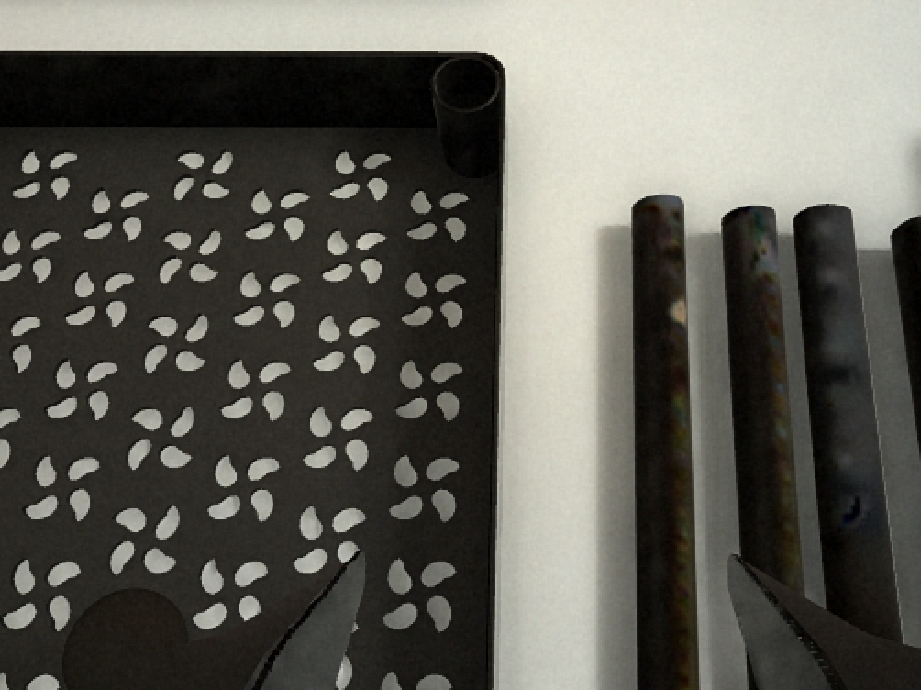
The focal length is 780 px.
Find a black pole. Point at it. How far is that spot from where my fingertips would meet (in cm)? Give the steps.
Where the fingertips would meet: at (545, 569), depth ≈ 10.7 cm
Black pole: at (835, 261), depth ≈ 24.6 cm
Ahead = object depth - fingertip depth = 24.6 - 10.7 = 13.9 cm
Right of the fingertips ≈ 9.1 cm
Down from the fingertips ≈ -6.7 cm
Distance = √(ahead² + right² + down²) = √(13.9² + 9.1² + (-6.7)²) = 17.9 cm
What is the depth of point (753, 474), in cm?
22.9
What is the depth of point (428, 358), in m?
0.252
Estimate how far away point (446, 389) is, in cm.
24.9
